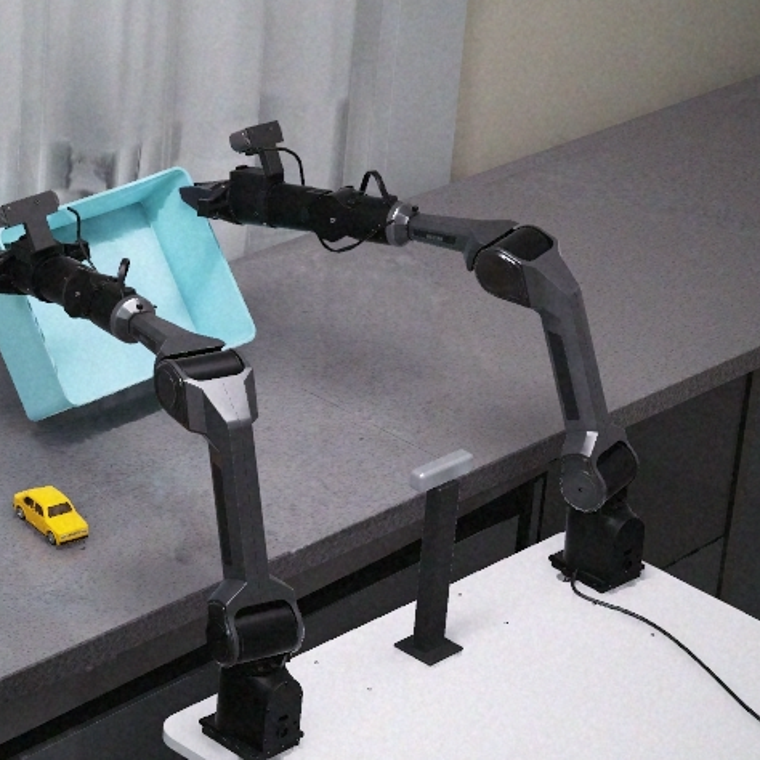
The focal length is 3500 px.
Query: What's the distance from my viewpoint to the yellow toy car seen at (x=32, y=509), in feet? Number only.
Result: 14
Query: the yellow toy car seen at (x=32, y=509) broader than 0.08 ft
Result: Yes
